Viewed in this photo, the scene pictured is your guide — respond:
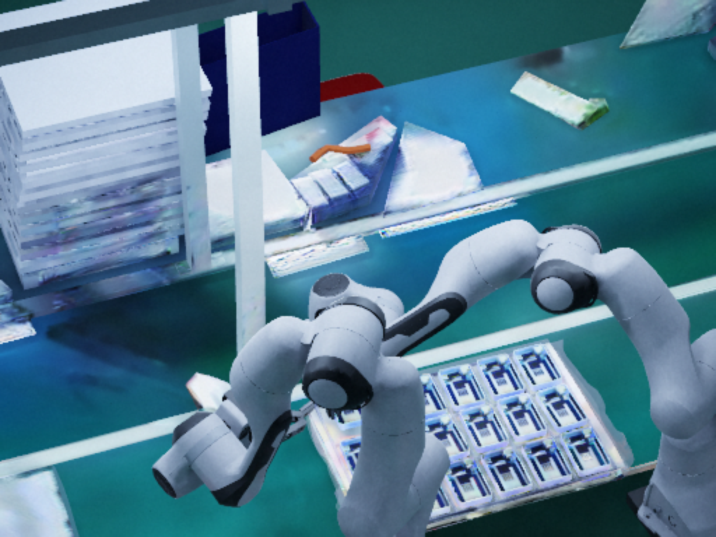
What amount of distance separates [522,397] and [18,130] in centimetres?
115.9

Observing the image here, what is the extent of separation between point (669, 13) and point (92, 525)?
2.09 metres

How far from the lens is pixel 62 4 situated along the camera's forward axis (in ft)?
15.74

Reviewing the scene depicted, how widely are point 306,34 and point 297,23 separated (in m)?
0.12

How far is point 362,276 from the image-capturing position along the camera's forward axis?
484.4 cm

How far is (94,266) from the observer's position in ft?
15.79

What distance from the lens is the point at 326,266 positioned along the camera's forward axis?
15.965 ft

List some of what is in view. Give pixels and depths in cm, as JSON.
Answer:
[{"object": "plastic tray", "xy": [604, 434], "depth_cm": 444.9}, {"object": "metal upright post", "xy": [244, 56], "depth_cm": 391.6}]

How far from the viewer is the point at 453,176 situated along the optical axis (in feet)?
16.59

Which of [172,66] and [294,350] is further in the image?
[172,66]

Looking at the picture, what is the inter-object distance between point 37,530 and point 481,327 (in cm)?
105.4

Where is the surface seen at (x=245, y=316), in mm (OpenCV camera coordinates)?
(-220, 94, 4345)

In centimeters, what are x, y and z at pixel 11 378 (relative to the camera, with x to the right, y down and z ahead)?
(-71.7, 22.7, 461.5)

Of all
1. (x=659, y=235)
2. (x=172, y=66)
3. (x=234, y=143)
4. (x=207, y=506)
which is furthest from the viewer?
(x=659, y=235)

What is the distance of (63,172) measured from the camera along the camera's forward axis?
15.080 ft

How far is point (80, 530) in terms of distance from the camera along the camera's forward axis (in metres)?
4.30

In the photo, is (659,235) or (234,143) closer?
(234,143)

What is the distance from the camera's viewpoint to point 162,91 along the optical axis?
15.034ft
